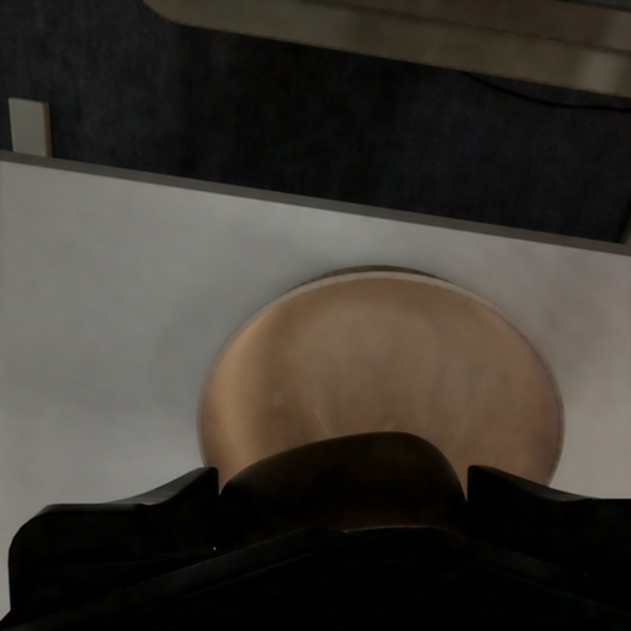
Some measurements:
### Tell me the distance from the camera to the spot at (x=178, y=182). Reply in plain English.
25.4 cm.

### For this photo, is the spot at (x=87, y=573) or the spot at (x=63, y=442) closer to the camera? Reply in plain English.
The spot at (x=87, y=573), by the look of it.

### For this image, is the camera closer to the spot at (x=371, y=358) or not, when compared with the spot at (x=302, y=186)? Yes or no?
Yes.

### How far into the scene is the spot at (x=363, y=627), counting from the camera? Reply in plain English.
6.3 cm or so.

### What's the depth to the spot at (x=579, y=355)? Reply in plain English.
Maybe 26.8 cm.

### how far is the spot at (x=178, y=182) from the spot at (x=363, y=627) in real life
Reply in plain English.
Roughly 22.9 cm in a straight line.

